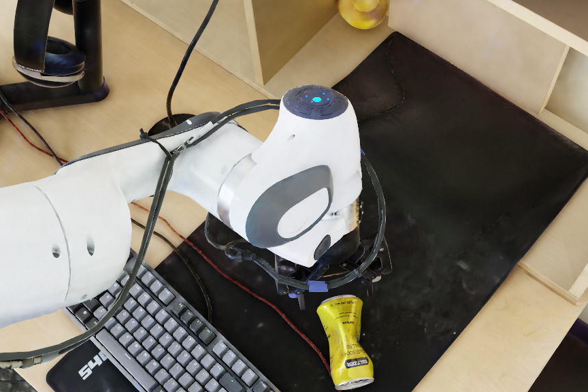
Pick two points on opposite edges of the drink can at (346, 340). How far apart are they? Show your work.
True span ~ 12.8 cm
Edges: (337, 296), (357, 387)
Apparent span = sqrt((357 - 337)**2 + (387 - 296)**2) = 93 px
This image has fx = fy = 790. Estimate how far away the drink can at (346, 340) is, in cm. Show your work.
Depth = focal length * true span / apparent span = 790 * 12.8 / 93 = 108.7 cm
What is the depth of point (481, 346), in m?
1.12
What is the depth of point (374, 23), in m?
1.34
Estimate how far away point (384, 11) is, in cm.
134.6
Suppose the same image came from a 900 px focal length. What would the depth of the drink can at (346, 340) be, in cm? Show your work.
Depth = focal length * true span / apparent span = 900 * 12.8 / 93 = 123.9 cm
